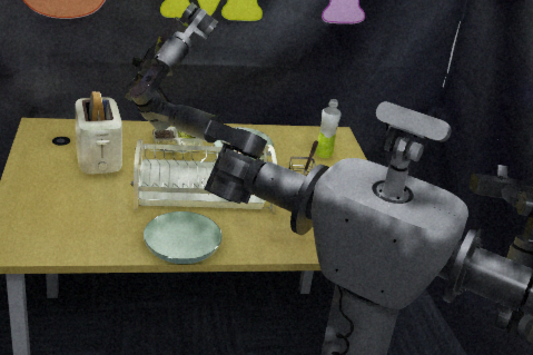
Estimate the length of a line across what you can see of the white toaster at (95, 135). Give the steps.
Actual size: about 14.2 cm
Edges: (75, 135), (122, 135)
Size in the image = 122 - 75 = 47 px
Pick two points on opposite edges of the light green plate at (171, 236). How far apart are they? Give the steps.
Actual size: about 21.1 cm
Edges: (143, 237), (221, 237)
Size in the image = 221 - 143 = 78 px
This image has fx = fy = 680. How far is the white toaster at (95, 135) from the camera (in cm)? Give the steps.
Distance from the camera = focal length * actual size / size in the image = 680 * 14.2 / 47 = 205.4 cm
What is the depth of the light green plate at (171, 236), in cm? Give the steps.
Distance from the camera = focal length * actual size / size in the image = 680 * 21.1 / 78 = 183.9 cm
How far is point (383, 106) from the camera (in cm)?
143.1
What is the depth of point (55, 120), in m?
2.372
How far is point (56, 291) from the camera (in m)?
2.636
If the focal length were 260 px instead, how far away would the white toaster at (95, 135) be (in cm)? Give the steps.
Distance from the camera = focal length * actual size / size in the image = 260 * 14.2 / 47 = 78.6 cm
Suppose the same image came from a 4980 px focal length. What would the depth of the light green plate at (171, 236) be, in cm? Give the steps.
Distance from the camera = focal length * actual size / size in the image = 4980 * 21.1 / 78 = 1347.2 cm
